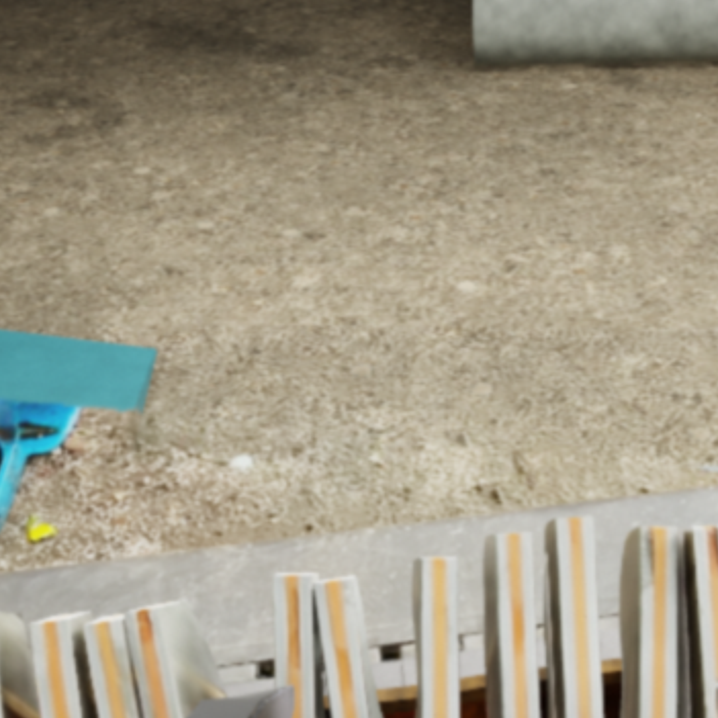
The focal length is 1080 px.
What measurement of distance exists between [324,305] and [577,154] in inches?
26.98

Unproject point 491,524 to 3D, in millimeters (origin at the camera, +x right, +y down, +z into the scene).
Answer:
(81, 101, 642)

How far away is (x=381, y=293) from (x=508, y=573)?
4.407 feet

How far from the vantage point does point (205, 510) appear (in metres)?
1.26

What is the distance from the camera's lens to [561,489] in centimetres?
123.8

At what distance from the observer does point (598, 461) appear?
1277 millimetres

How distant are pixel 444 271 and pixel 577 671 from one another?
1401mm

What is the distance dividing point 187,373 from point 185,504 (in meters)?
0.29

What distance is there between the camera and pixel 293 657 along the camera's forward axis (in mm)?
327

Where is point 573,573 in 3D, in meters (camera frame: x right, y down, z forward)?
(0.068, 0.068, 0.331)

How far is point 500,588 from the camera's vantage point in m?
0.33

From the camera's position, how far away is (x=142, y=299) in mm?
1704

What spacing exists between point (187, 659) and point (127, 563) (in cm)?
31.4

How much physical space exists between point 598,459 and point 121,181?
1185mm

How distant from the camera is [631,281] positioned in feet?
5.37

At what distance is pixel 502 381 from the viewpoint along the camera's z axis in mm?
1437

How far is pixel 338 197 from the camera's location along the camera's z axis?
196.7cm

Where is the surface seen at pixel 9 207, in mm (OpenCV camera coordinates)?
(-631, -268, 2032)
